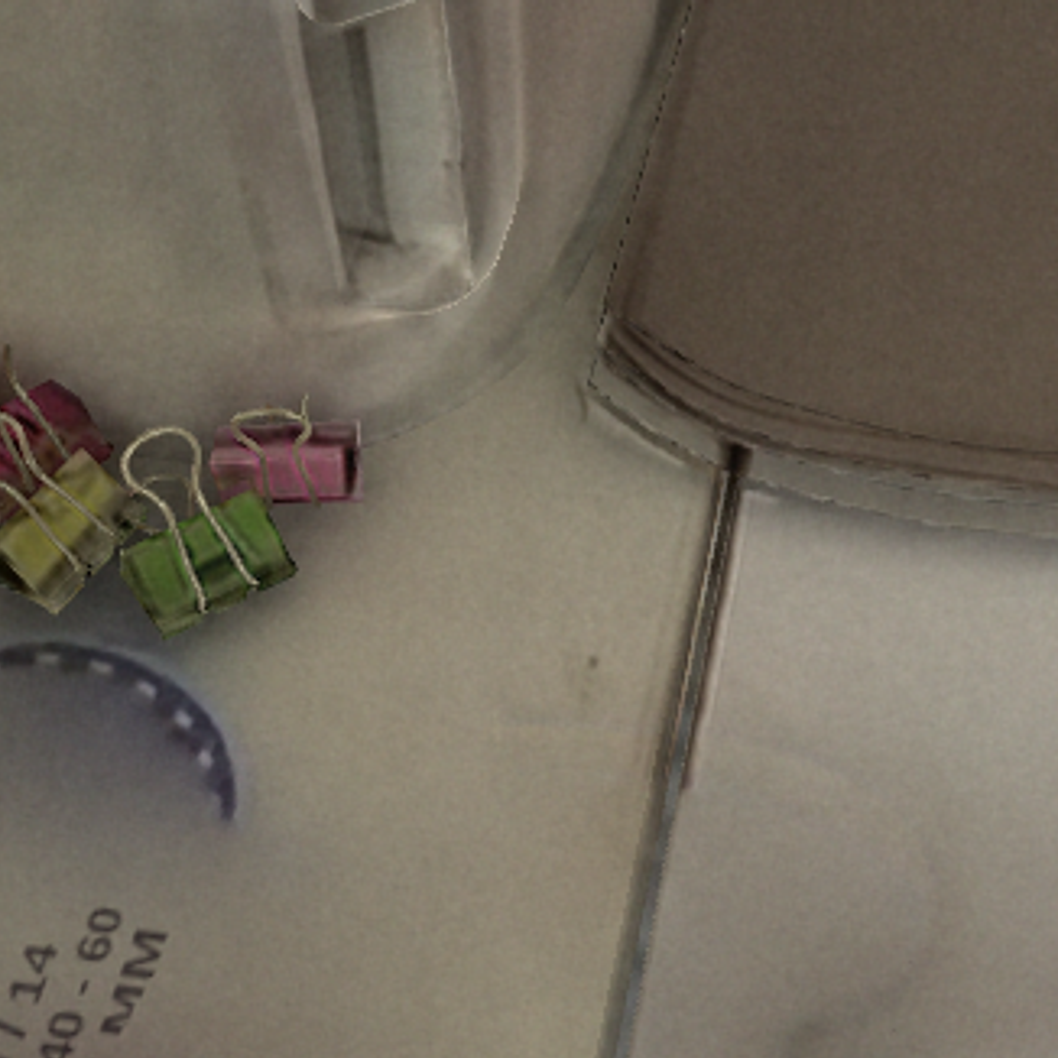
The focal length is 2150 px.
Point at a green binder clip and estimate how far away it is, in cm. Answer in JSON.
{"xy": [206, 576], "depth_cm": 27.8}
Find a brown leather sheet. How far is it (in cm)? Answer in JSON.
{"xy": [829, 439], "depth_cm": 29.6}
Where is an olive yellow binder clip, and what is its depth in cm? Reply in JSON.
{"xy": [73, 533], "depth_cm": 28.2}
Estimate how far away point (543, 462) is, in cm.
29.9
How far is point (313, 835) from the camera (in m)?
0.261
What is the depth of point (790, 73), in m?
0.342
